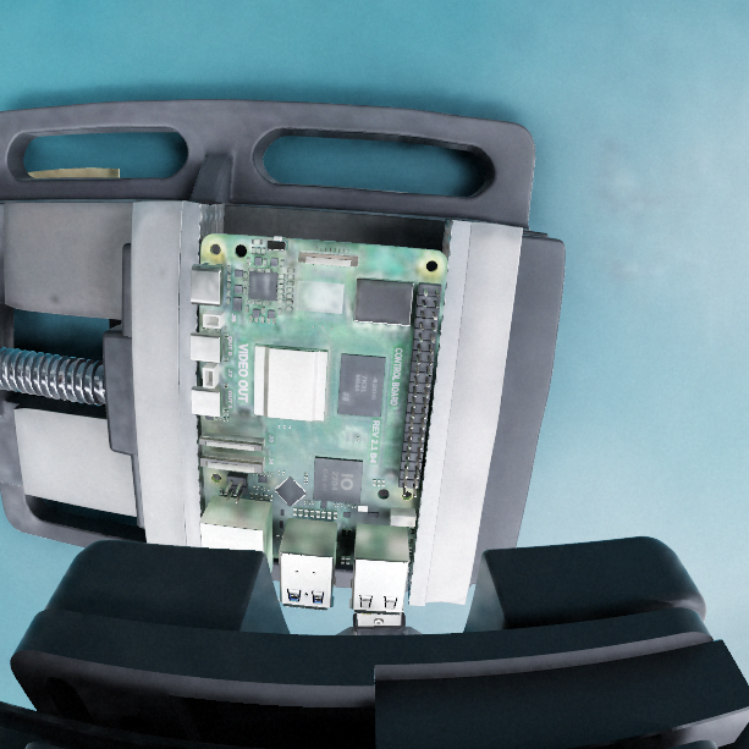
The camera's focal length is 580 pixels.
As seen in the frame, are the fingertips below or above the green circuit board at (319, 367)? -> The fingertips appear below the green circuit board at (319, 367) in the frame.
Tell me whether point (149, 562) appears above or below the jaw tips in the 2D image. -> In the 2D image, point (149, 562) is above the jaw tips.
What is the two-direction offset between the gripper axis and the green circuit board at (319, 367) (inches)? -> Move the gripper 0.5in left and 3.1in up.
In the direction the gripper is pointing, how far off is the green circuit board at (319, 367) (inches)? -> The green circuit board at (319, 367): 0.5in.
